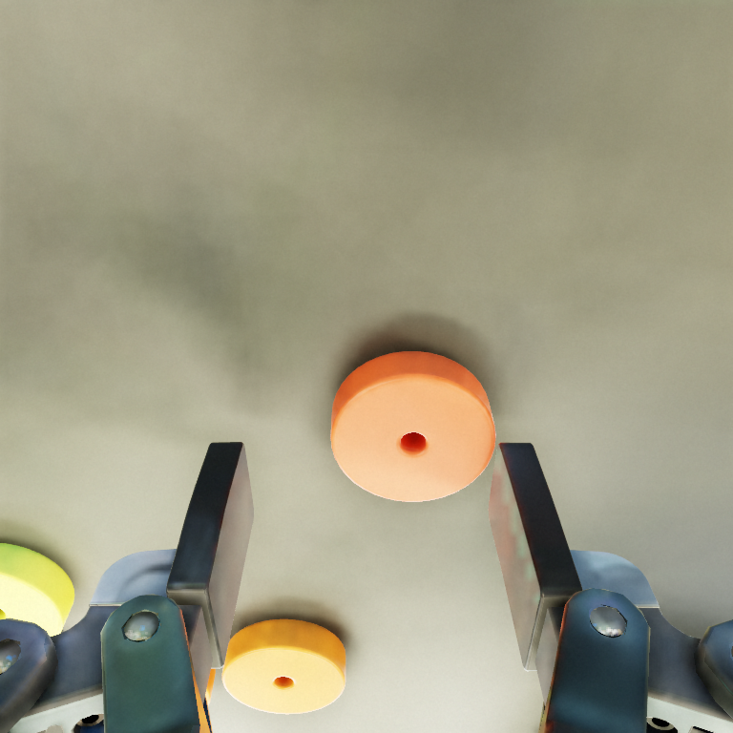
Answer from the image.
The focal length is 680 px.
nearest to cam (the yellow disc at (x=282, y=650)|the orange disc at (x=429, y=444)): The orange disc
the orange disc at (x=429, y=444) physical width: 1.3 inches
